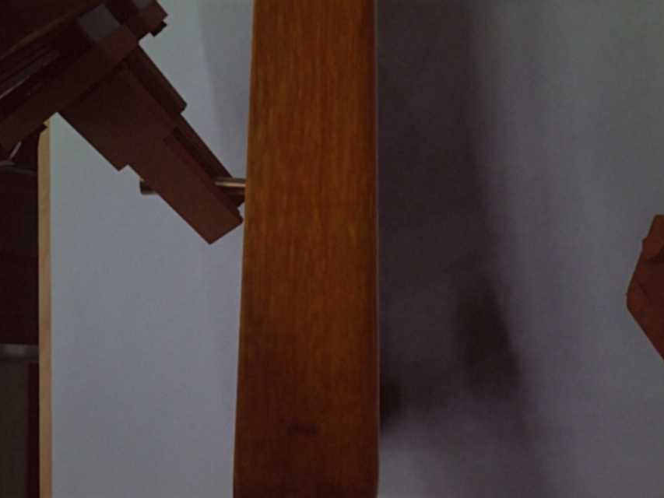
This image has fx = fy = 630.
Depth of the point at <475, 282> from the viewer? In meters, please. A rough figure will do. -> 0.17 m
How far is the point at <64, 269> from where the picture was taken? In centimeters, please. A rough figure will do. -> 45 cm
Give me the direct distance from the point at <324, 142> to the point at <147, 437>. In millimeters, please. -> 249 mm
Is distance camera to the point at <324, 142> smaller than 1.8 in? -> no
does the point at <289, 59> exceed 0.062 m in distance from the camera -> yes
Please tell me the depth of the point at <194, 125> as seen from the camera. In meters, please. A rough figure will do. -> 0.32 m
